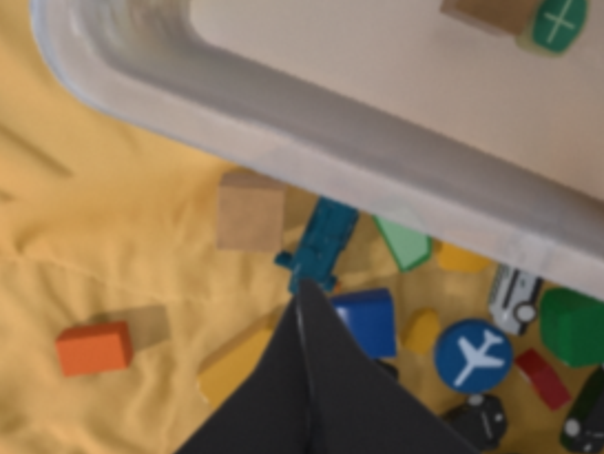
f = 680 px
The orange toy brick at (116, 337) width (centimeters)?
Approx. 2.3 centimetres.
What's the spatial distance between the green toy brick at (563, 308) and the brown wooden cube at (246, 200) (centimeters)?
Approx. 16.0 centimetres.
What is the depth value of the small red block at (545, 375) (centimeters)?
Approx. 33.6 centimetres.
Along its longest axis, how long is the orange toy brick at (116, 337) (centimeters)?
Approx. 3.6 centimetres.
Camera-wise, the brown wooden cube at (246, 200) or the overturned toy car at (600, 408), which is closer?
The brown wooden cube.
